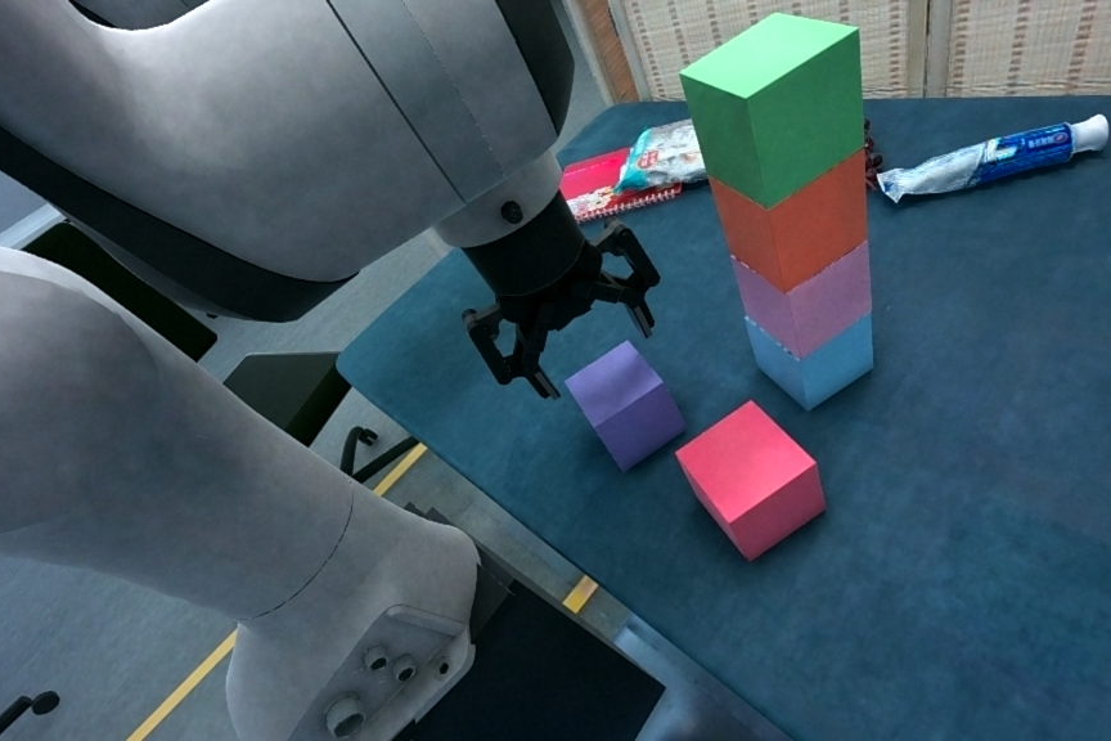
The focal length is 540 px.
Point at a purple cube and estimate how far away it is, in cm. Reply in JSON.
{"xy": [616, 396], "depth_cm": 45.5}
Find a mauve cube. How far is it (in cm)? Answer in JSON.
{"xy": [812, 309], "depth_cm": 38.7}
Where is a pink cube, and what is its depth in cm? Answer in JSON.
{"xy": [767, 467], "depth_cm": 36.5}
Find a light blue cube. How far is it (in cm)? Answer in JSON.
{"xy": [858, 353], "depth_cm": 44.4}
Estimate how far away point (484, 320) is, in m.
0.380
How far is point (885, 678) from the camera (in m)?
0.326
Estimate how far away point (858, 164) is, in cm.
33.1
